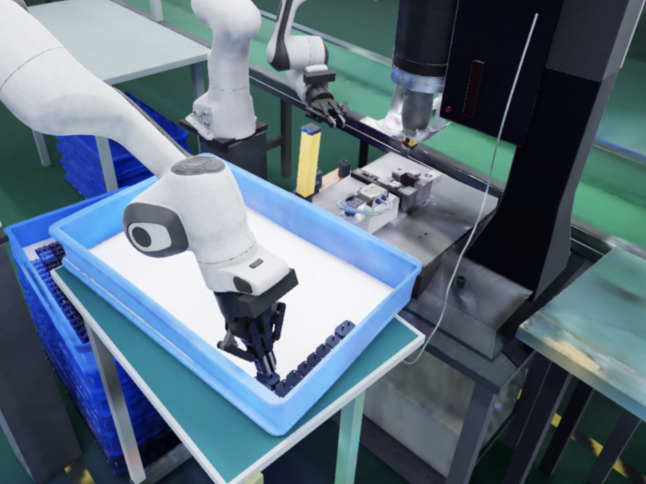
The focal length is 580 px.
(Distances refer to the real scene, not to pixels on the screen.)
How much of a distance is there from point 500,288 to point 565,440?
2.282ft

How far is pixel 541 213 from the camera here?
3.665 feet

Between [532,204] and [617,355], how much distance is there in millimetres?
310

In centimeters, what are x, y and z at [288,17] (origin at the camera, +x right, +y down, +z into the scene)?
(-9.7, -62.6, 159.4)

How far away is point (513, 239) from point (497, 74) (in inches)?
12.99

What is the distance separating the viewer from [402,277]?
1.11m

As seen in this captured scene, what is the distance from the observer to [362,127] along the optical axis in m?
1.80

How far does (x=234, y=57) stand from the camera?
4.871 feet

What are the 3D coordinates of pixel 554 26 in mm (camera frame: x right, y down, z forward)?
(376, -351, 945)

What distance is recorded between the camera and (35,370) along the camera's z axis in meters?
1.43

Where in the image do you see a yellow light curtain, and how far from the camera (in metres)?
[308, 139], 1.224 metres

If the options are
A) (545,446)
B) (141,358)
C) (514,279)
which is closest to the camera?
(141,358)

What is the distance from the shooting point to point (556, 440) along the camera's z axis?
5.383 feet

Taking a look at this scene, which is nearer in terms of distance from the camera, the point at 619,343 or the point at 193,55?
the point at 619,343

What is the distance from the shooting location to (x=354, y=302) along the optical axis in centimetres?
110.9

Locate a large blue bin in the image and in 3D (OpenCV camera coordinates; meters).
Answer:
[373,257], at (0.100, 0.031, 1.141)

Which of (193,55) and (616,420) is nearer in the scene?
(616,420)

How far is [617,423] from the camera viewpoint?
1560 millimetres

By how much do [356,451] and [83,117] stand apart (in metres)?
0.81
